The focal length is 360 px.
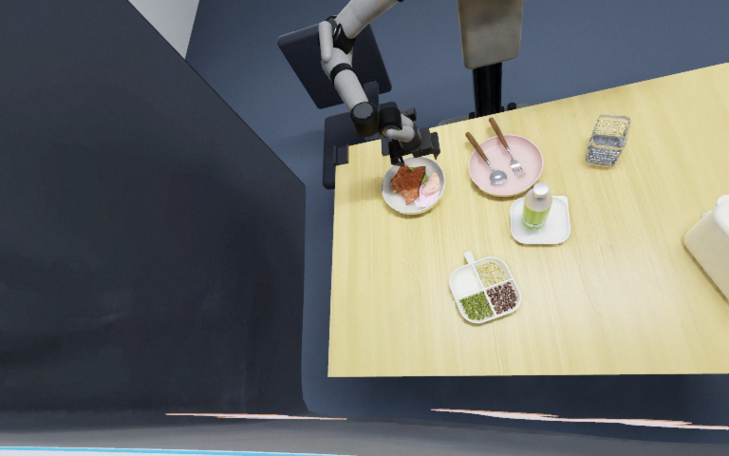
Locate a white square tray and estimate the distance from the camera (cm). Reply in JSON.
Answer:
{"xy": [559, 227], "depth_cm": 95.7}

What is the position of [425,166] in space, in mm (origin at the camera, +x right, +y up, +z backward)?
(188, 188, -1121)

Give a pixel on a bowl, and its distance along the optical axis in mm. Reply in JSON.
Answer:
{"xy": [437, 168], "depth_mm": 1123}

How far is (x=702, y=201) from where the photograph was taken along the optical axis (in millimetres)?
878

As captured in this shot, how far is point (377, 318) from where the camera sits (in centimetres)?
102.2

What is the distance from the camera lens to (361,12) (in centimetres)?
90.4

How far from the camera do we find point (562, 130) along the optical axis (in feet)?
3.473

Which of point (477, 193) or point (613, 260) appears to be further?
point (477, 193)

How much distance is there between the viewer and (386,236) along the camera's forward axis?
110.9cm

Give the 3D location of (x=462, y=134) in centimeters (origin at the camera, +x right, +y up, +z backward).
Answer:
(31.2, 29.7, -115.9)

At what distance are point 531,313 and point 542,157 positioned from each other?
0.429 meters

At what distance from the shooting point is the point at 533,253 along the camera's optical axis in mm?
956

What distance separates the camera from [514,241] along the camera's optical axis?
0.983 m

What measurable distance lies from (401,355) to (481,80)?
1.056 metres

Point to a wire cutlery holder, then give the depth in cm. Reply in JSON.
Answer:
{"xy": [619, 143], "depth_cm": 98.2}

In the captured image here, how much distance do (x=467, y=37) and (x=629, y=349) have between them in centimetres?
91.5

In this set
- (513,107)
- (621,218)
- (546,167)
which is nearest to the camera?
(621,218)

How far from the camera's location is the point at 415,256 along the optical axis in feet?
3.466

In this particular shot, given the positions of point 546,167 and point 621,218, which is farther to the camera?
point 546,167

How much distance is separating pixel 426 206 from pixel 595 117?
1.771ft

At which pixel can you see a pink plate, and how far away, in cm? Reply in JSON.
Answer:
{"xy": [477, 172], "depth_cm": 108.9}

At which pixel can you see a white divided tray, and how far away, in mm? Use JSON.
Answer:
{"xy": [466, 284], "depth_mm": 977}
